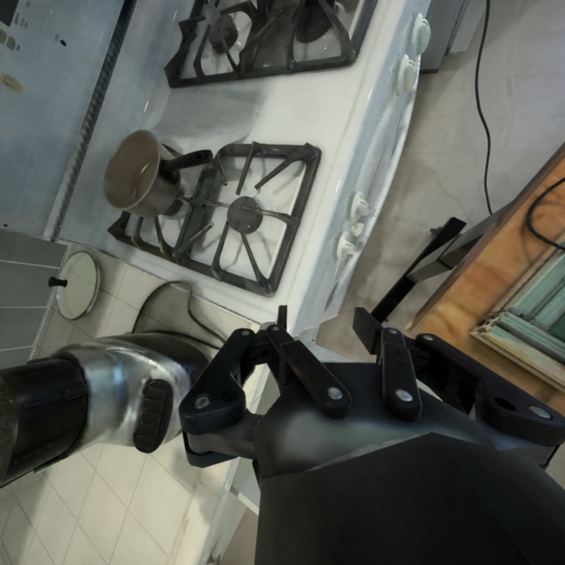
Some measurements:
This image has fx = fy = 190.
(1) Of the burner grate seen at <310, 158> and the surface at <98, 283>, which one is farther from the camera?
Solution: the surface at <98, 283>
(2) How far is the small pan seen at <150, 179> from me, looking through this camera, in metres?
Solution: 0.416 metres
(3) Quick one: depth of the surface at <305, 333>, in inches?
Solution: 27.8 inches
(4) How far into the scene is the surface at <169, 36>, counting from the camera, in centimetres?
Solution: 49.3 centimetres
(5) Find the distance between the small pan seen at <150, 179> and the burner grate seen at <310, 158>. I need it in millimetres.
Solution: 354 millimetres
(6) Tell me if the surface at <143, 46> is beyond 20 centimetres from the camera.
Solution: yes
